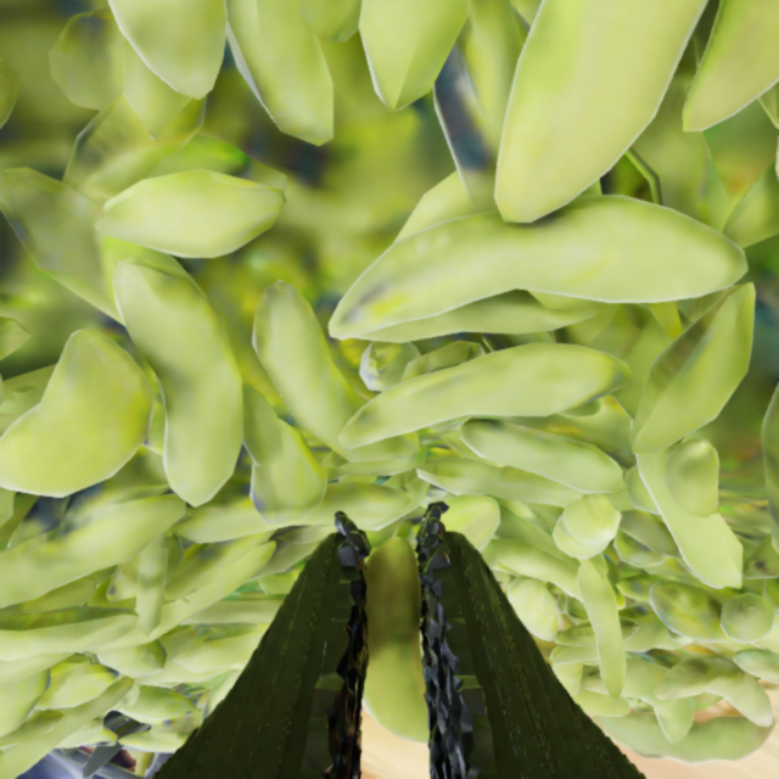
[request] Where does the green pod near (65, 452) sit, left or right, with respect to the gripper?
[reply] That's left.
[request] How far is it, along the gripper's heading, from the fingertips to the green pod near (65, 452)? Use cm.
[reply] It's 0.9 centimetres.
